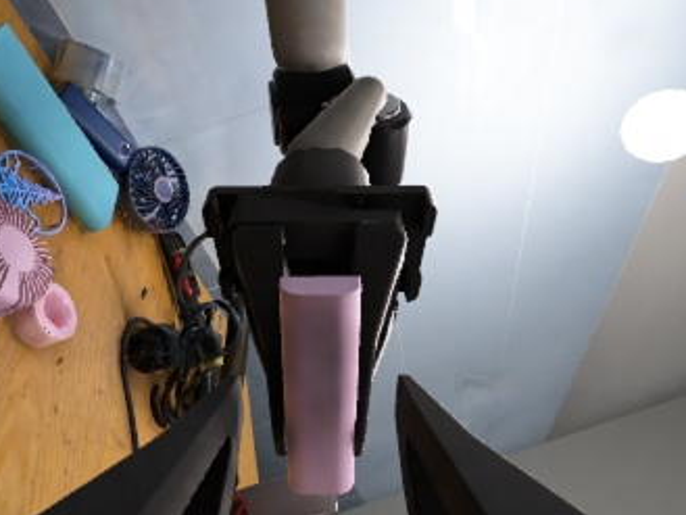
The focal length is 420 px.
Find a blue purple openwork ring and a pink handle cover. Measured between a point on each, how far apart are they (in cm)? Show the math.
Blue purple openwork ring: pixel (26, 188), depth ≈ 32.2 cm
Pink handle cover: pixel (322, 351), depth ≈ 11.8 cm
Offset across the image ≈ 23.6 cm
Depth offset = 32.2 − 11.8 = 20.4 cm
Straight-line distance = √(offset across the image² + depth offset²) = √(23.6² + 20.4²) = 31.2 cm
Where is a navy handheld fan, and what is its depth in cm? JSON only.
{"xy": [113, 151], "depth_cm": 45.3}
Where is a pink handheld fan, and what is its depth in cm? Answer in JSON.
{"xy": [7, 270], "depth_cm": 23.9}
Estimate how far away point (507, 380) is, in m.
1.409
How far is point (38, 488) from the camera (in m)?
0.257
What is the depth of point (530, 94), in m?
0.662
